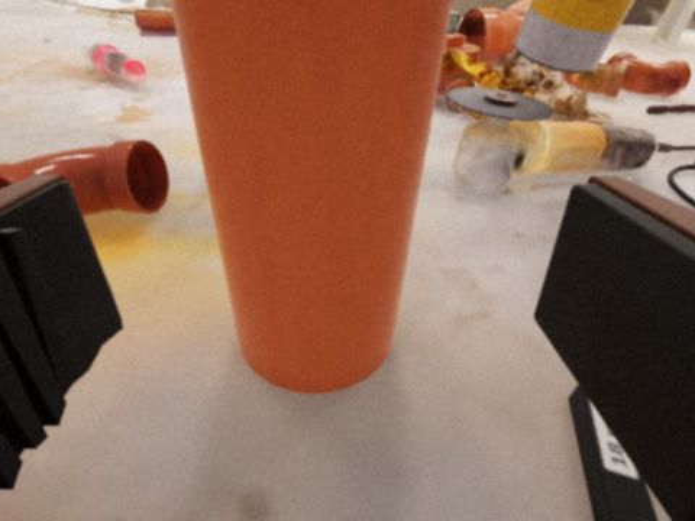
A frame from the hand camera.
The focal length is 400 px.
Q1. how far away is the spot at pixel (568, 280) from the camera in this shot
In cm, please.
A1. 6.1 cm.

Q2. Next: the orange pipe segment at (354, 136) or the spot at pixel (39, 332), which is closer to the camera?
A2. The spot at pixel (39, 332).

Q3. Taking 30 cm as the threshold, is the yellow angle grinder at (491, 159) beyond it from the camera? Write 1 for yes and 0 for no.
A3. 1

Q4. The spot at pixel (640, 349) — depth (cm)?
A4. 4.6 cm.

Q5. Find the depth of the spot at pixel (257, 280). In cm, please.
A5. 19.1 cm.

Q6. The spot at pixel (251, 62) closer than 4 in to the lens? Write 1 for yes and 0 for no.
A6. 0

